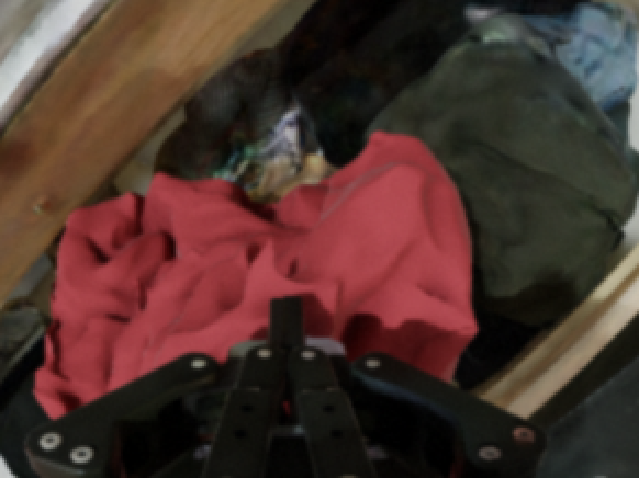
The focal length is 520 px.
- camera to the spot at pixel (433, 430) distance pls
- 13 cm
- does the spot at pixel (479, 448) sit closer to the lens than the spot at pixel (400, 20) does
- yes
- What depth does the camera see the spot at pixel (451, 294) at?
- 21 cm
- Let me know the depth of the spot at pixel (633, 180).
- 35 cm
